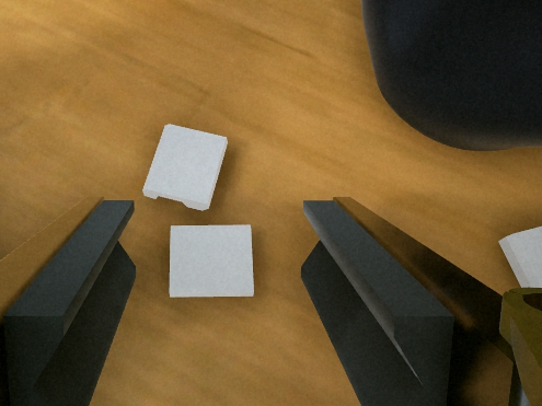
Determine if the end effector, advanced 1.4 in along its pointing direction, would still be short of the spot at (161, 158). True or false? false
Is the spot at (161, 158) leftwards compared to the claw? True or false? true
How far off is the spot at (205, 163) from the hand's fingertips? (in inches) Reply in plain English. Distance from the fingertips to the spot at (205, 163): 1 in.
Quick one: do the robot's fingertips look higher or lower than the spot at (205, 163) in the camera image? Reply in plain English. In the camera image, the robot's fingertips appear lower than the spot at (205, 163).
